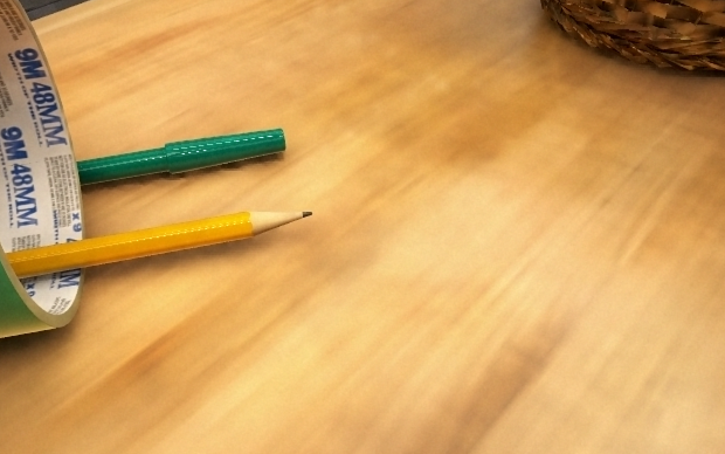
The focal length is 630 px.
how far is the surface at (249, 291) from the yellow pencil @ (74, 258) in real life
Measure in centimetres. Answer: 4.8
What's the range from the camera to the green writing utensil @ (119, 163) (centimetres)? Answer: 19.9
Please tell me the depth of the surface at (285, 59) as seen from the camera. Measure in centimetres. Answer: 26.7
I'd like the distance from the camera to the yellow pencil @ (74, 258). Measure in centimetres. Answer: 16.6
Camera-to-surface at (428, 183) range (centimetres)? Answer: 20.6
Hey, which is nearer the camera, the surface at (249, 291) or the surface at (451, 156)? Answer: surface at (249, 291)
